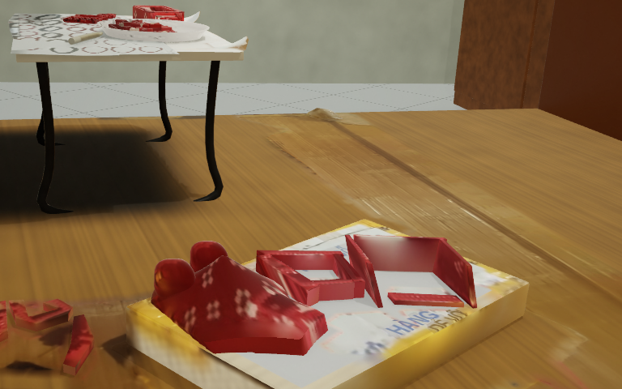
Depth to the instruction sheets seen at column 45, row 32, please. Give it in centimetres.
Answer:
122.7 cm.
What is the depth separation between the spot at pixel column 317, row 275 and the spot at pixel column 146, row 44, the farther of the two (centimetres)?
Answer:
26.6 cm.
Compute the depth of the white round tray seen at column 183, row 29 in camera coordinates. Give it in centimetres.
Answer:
133.1 cm.
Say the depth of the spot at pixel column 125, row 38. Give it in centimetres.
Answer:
120.1 cm.
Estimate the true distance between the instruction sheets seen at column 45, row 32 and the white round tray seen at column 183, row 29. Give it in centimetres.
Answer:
22.8 cm.
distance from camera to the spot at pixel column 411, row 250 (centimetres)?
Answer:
90.9 cm.
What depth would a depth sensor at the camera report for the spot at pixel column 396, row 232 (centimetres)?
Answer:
103.7 cm.
